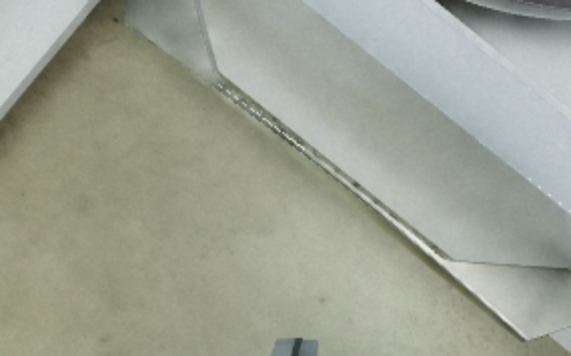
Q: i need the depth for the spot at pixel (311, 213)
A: 86.0 centimeters
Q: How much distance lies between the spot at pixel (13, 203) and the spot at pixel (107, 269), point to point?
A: 14.3 centimeters
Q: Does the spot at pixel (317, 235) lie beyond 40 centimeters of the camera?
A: yes
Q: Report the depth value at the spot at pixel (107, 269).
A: 86.3 centimeters
